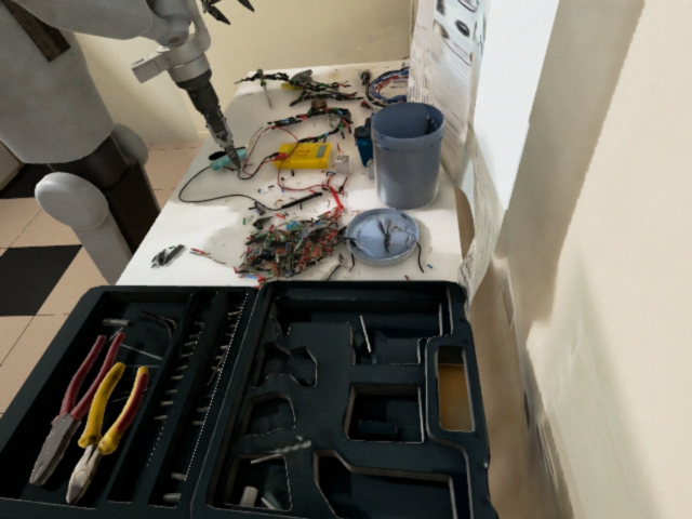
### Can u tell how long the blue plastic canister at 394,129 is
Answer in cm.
20.6 centimeters

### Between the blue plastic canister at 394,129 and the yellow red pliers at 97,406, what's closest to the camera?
the yellow red pliers

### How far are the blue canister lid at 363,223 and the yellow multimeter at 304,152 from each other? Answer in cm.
26.7 centimeters

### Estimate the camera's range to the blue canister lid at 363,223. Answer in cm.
76.9 centimeters

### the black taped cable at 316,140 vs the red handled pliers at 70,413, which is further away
the black taped cable

